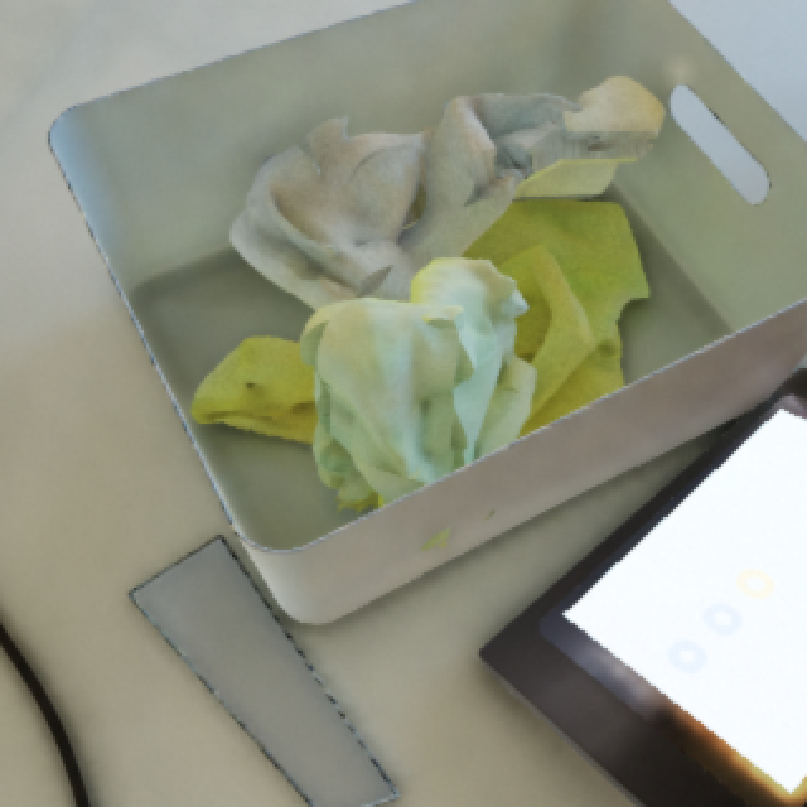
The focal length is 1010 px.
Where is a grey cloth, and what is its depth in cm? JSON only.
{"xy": [389, 197], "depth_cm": 62.0}
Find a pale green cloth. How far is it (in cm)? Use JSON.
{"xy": [455, 334], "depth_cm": 49.9}
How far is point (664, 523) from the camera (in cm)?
59.0
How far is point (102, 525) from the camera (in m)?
0.587
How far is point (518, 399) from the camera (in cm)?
57.2
